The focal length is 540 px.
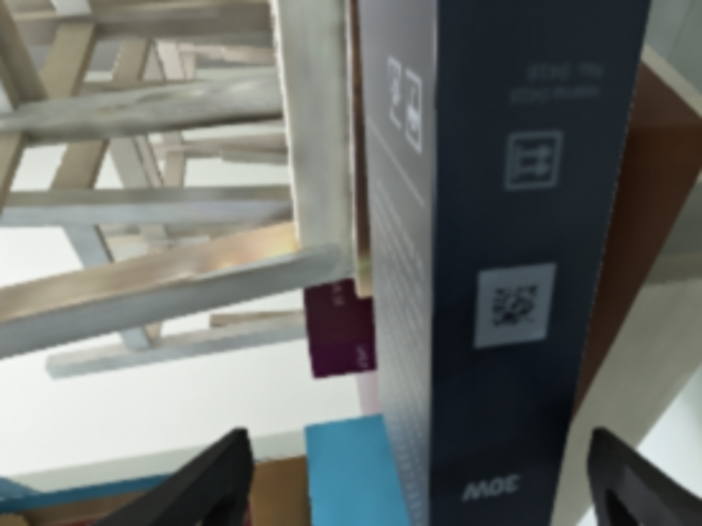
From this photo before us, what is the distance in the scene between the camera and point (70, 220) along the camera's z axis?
792 millimetres

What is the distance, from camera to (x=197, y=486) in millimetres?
112

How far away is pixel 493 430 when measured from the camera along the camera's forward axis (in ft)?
0.400

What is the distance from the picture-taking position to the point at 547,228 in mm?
100

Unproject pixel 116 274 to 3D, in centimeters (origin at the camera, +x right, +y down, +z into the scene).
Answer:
(-17.6, 1.2, 46.3)

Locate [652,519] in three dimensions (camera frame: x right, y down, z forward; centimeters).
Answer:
(5.9, 4.9, 9.3)

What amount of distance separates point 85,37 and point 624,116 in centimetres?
96.8

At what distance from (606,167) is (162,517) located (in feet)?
0.333

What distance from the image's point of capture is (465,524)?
13.6cm

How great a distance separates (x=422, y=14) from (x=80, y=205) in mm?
774

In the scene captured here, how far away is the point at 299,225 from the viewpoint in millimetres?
440

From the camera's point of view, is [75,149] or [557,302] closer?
[557,302]

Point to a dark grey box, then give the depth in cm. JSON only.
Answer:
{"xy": [529, 111], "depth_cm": 8.9}

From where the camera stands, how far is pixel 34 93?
0.698m

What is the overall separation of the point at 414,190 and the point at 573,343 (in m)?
0.048

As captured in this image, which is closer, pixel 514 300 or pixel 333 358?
pixel 514 300

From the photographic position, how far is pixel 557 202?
0.319 feet

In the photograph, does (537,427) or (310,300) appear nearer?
(537,427)
